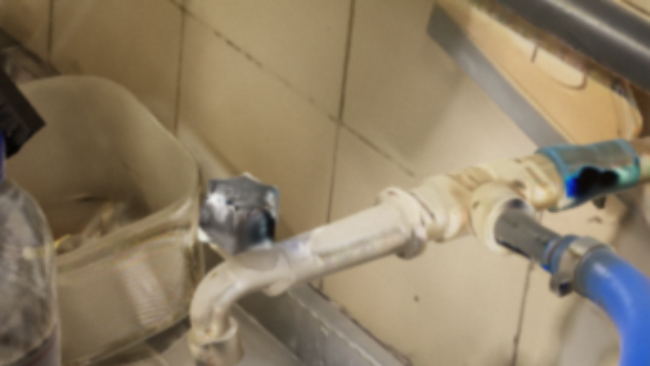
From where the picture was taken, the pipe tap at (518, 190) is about 76.8 centimetres away.
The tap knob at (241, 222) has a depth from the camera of 69.9 centimetres.
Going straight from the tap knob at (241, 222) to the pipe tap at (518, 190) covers 12.8 centimetres.
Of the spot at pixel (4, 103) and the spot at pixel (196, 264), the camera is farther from the spot at pixel (196, 264).
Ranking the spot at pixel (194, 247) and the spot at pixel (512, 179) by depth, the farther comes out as the spot at pixel (194, 247).
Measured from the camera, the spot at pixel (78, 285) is 104.6 centimetres away.
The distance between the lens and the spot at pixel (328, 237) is 73.6 centimetres.
